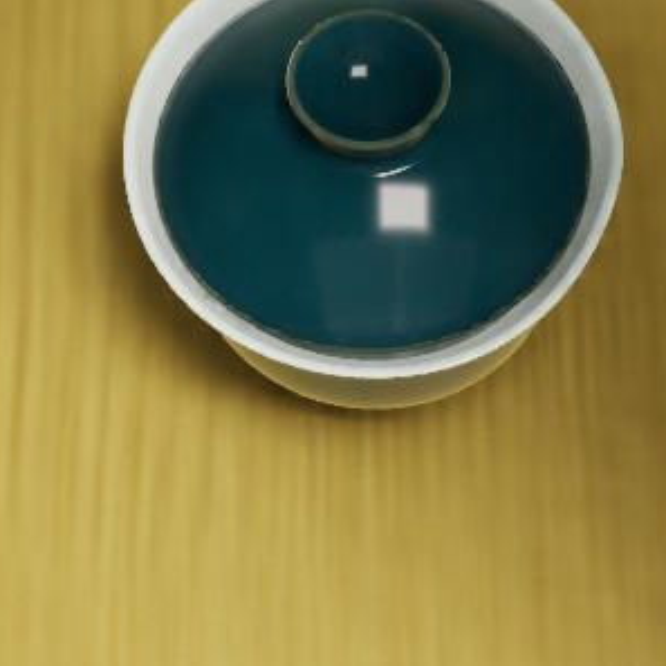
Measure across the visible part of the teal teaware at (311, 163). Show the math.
Physical span: about 7.4 cm
Edge pixels: (153, 163), (592, 163)
Span in the image = 592 - 153 = 439 px
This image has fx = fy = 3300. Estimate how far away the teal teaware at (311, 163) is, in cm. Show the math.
Distance from the camera = focal length * physical span / span in the image = 3300 * 7.4 / 439 = 55.6 cm
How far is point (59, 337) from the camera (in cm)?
59.1
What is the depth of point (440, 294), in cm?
54.1
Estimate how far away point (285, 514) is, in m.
0.575
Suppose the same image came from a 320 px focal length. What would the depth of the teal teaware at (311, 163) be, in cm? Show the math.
Distance from the camera = focal length * physical span / span in the image = 320 * 7.4 / 439 = 5.4 cm
